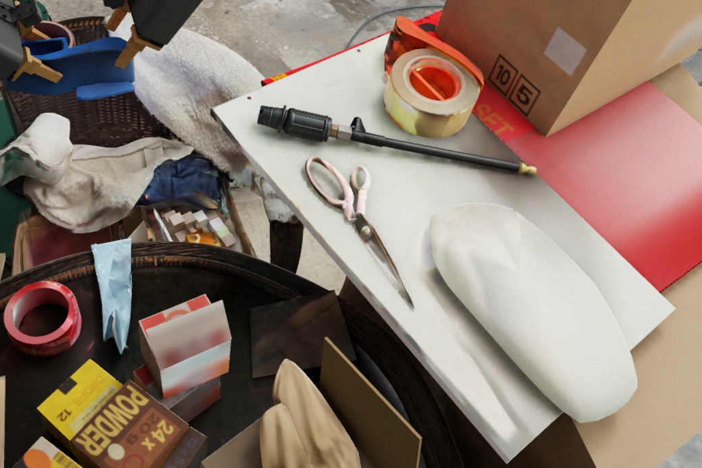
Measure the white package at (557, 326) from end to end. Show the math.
Actual size ≈ 28.7 cm
Edges: (451, 206), (625, 403)
Size in the image = √((625 - 451)² + (403 - 206)²) = 263 px
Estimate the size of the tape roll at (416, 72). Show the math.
Actual size ≈ 13.9 cm
Edges: (396, 123), (447, 44)
Size in the image = √((447 - 396)² + (123 - 44)²) = 94 px
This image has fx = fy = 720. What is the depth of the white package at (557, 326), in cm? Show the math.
Depth = focal length · actual size / size in the image = 720 · 28.7 / 263 = 78.6 cm
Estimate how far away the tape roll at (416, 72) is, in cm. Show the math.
Depth = focal length · actual size / size in the image = 720 · 13.9 / 94 = 106.5 cm
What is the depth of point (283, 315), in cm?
107.5
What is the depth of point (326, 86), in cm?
104.5
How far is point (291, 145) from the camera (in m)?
0.972
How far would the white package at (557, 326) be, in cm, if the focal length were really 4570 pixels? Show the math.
Depth = focal length · actual size / size in the image = 4570 · 28.7 / 263 = 498.7 cm
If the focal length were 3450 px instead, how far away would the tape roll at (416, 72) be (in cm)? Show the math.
Depth = focal length · actual size / size in the image = 3450 · 13.9 / 94 = 510.2 cm
